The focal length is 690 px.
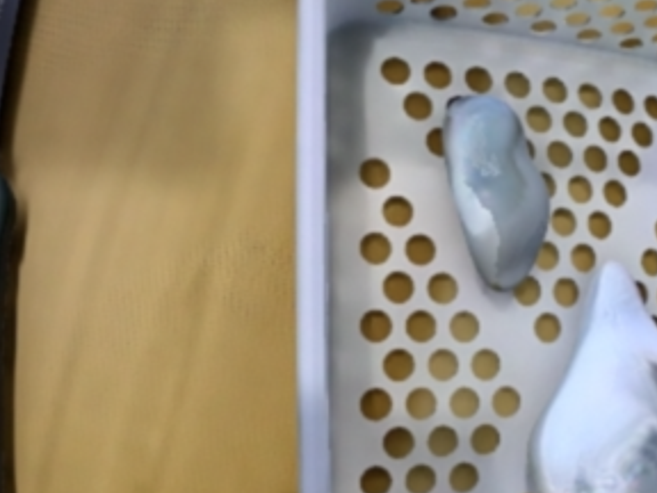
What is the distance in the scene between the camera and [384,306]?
0.671ft

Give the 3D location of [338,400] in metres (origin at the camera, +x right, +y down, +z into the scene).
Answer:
(0.003, 0.045, 0.198)

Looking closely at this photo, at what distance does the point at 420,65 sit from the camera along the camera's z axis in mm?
220

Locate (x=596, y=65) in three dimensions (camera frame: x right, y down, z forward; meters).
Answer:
(0.095, -0.067, 0.231)

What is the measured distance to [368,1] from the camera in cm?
20.6

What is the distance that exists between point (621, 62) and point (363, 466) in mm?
169

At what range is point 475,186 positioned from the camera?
201 millimetres

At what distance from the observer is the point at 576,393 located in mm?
186

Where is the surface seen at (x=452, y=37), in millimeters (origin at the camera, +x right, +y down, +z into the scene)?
(41, -70, 223)

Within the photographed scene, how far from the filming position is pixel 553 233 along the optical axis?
0.218 meters

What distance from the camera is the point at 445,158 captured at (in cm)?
21.1

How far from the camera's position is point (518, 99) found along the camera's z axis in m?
0.224

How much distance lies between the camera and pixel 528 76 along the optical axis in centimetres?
22.6
